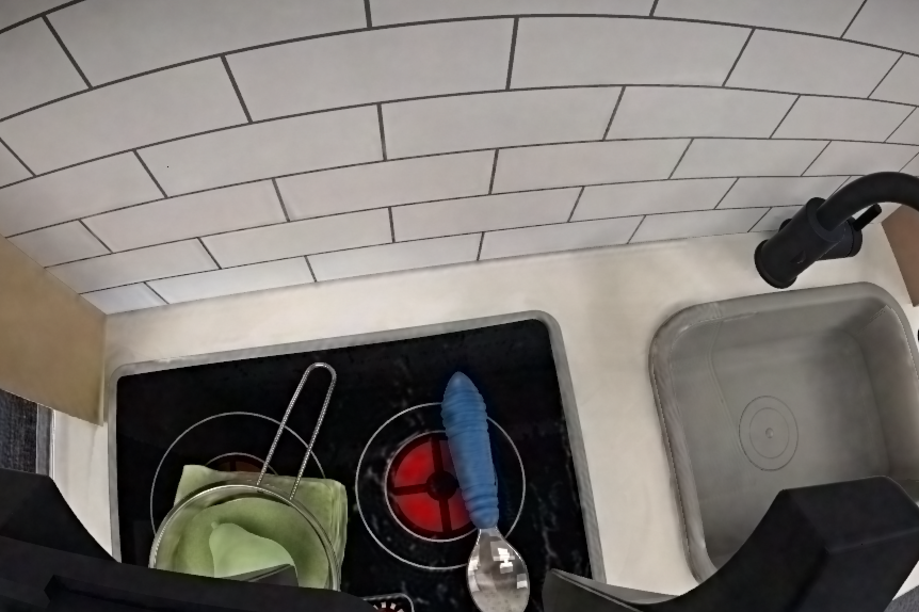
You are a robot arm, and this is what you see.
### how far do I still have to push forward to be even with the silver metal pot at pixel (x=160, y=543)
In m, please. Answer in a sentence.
Only counting the approach direction, the silver metal pot at pixel (x=160, y=543) is forward of the fingertip plane by 0.067 meters.

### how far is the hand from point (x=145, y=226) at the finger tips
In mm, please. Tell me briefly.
Point (x=145, y=226) is located 200 millimeters from the end effector's fingertips.

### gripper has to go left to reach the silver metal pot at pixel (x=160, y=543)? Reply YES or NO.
YES

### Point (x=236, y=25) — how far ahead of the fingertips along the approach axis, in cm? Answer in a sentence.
Ignoring sideways offset, point (x=236, y=25) is ahead of the fingertips along the gripper's axis by 6.4 centimeters.

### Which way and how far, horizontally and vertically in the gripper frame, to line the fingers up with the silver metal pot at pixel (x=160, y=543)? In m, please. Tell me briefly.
Go 0.129 meters left and 0.070 meters down.

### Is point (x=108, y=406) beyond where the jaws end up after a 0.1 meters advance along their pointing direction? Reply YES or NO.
YES

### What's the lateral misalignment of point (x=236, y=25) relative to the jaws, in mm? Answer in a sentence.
With respect to the gripper tips, the lateral displacement of point (x=236, y=25) is 60 millimeters left.

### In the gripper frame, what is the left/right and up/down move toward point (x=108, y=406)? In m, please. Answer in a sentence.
It's 0.190 meters left and 0.040 meters down in the gripper's frame.

